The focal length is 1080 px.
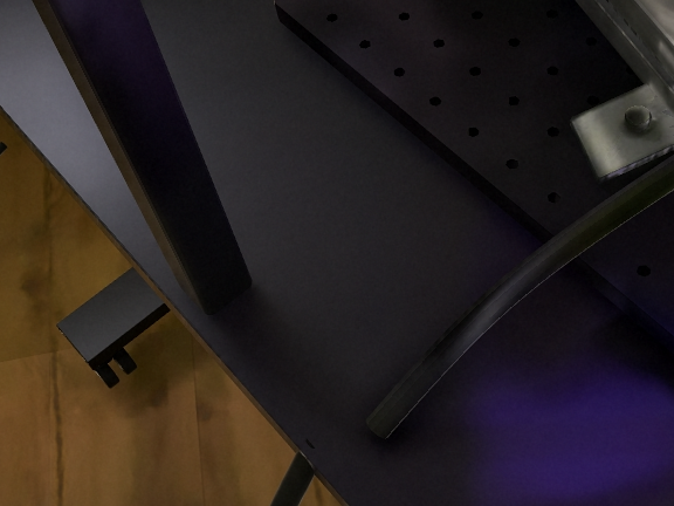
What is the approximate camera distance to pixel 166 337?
4.394 feet

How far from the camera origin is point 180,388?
4.265 ft

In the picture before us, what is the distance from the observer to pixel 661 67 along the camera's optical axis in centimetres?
47.0

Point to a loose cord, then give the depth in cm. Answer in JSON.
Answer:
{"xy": [530, 278], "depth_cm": 40.1}

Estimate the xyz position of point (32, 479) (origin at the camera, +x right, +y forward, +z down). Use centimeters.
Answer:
(-35.5, 126.4, 26.4)

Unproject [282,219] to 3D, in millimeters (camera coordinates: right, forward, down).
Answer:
(-25, 494, -15)

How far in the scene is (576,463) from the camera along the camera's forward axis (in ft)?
1.366

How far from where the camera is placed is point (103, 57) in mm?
336

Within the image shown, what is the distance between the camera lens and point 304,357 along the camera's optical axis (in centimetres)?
45.5

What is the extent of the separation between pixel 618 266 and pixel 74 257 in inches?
42.58

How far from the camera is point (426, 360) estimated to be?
0.415m

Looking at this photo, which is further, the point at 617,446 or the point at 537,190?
the point at 537,190

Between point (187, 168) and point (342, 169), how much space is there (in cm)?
12.3

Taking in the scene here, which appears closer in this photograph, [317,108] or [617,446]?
[617,446]

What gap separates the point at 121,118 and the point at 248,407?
94.5cm

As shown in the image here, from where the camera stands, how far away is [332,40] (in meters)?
0.531

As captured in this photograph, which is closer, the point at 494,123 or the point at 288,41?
the point at 494,123

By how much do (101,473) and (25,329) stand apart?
9.15 inches
